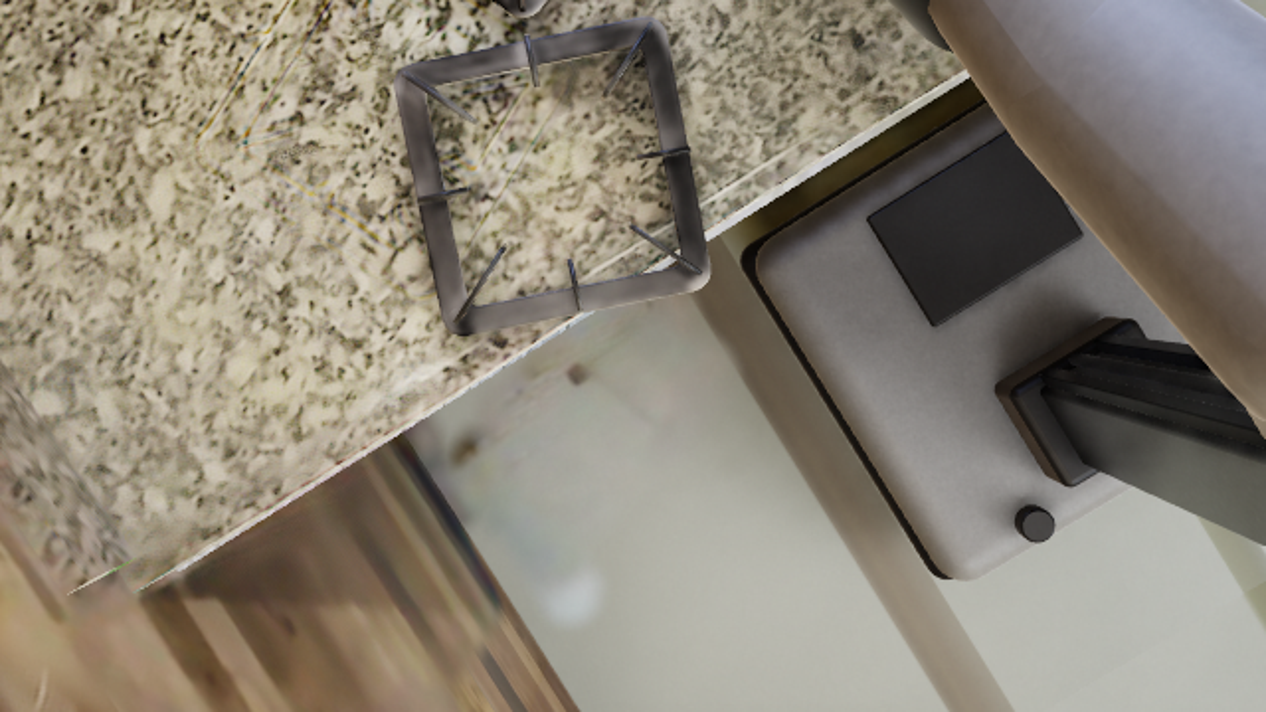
Edge to edge, the dark grey burner grate at column 691, row 226 spans about 18 centimeters.
